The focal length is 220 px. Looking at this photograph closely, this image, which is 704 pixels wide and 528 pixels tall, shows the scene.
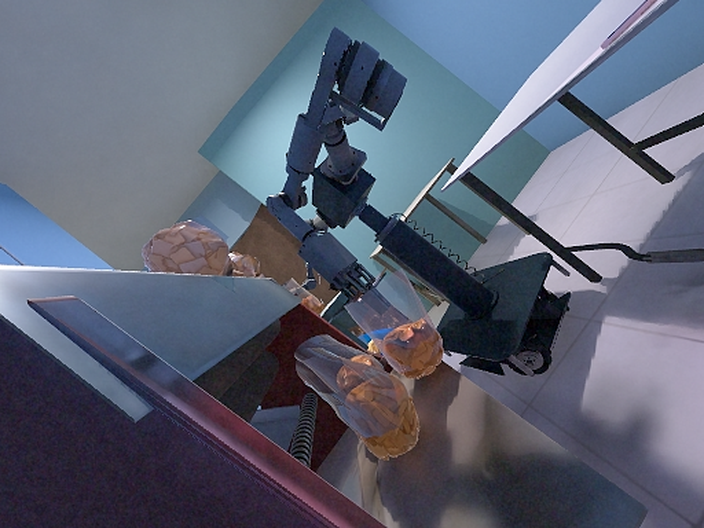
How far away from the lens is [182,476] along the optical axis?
0.351 ft

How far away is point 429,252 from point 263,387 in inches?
31.97

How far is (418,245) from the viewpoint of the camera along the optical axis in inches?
39.04

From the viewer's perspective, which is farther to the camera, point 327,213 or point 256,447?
point 327,213

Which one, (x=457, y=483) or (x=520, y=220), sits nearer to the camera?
(x=457, y=483)

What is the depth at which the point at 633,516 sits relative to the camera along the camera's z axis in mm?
161

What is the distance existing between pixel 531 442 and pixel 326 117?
76.2 centimetres

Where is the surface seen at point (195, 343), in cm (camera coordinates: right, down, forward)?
(-11.7, 5.9, 16.8)

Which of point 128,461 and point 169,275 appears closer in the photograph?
point 128,461

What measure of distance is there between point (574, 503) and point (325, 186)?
974mm

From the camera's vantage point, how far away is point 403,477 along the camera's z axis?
345 millimetres

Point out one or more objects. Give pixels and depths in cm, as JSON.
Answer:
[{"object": "snack bag", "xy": [395, 312], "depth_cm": 41.9}]

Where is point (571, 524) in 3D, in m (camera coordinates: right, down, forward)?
(0.178, 0.212, 0.181)

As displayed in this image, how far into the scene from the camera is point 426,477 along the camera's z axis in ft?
1.027

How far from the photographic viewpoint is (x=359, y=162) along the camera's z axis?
2.745ft

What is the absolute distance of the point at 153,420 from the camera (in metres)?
0.107

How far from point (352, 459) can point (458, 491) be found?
29.4 centimetres

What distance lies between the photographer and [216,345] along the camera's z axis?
0.182 m
